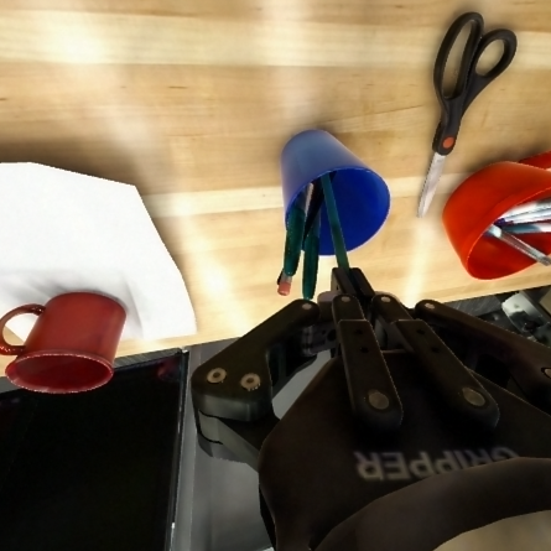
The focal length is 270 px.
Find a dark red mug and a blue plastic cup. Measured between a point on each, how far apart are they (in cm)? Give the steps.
Dark red mug: at (50, 359), depth ≈ 31.6 cm
Blue plastic cup: at (357, 223), depth ≈ 24.3 cm
Gap in the image plane ≈ 37.2 cm
Depth gap = 31.6 - 24.3 = 7.3 cm
Total distance = sqrt(gap in the image plane^2 + depth gap^2) = sqrt(37.2^2 + 7.3^2) = 37.9 cm
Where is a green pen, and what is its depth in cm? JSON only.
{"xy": [336, 234], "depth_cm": 18.7}
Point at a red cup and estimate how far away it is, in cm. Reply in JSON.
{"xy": [487, 255], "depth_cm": 37.1}
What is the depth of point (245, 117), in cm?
23.3
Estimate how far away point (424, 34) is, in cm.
22.0
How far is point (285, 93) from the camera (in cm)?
22.7
